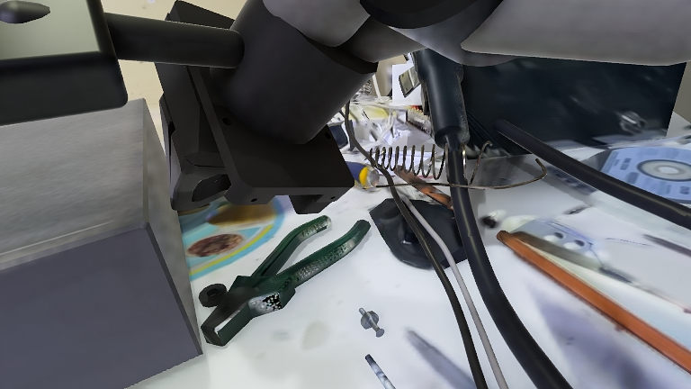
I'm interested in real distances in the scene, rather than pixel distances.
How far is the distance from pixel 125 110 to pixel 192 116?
29.5 cm

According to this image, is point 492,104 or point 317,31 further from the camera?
point 492,104

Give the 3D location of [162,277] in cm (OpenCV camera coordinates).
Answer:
(-8.7, 3.9, 18.6)

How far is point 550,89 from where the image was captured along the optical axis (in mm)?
384

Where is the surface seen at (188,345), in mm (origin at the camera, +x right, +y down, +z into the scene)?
(-82, 79, 206)

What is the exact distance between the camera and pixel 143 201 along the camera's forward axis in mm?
194

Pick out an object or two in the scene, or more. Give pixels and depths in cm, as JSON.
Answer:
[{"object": "thin black cable", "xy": [454, 301], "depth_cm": 23.2}, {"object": "green handled pliers", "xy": [267, 292], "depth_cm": 24.7}, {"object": "orange stick", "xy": [636, 322], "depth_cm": 20.0}]

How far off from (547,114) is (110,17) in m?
0.390

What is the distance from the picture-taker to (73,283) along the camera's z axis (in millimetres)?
169

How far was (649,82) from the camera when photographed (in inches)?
15.09

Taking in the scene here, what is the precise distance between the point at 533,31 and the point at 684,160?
1.185 ft

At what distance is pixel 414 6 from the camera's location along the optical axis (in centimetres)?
10.2

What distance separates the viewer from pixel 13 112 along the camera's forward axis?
11.0 cm

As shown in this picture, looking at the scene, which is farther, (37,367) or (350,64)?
(37,367)

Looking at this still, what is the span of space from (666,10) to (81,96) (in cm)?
14.6

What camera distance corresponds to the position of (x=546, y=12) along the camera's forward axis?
0.092 metres

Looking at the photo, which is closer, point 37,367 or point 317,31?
point 317,31

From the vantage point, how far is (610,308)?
0.210 meters
